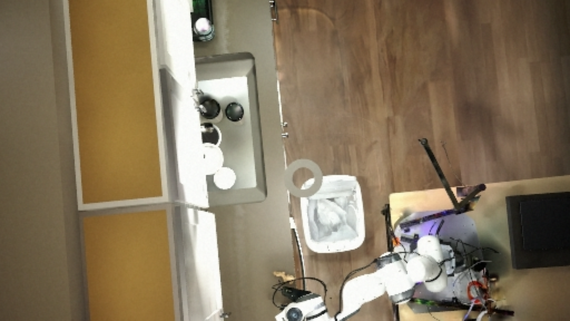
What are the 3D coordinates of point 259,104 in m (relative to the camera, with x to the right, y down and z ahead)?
(-0.121, -0.272, 4.054)

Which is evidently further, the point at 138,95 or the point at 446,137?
the point at 446,137

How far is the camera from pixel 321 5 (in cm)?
502.1

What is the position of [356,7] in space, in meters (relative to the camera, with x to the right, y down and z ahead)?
(0.430, -0.916, 5.012)

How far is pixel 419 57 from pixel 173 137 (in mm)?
2617

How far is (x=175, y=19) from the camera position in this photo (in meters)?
3.08

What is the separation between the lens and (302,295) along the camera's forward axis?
375.6 cm

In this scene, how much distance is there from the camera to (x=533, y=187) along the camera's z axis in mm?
4158

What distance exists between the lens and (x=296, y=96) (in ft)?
16.32

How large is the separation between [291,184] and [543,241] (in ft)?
6.52

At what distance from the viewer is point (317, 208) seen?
4496 mm

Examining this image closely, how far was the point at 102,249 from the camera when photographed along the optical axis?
8.697ft

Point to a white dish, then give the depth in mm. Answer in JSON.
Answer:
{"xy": [222, 180], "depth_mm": 4226}

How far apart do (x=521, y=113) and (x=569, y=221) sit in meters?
1.06

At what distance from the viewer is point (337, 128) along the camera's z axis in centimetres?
495.0

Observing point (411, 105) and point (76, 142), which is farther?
point (411, 105)

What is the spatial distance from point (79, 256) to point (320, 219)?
6.694ft

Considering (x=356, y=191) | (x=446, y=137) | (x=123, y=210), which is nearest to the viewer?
(x=123, y=210)
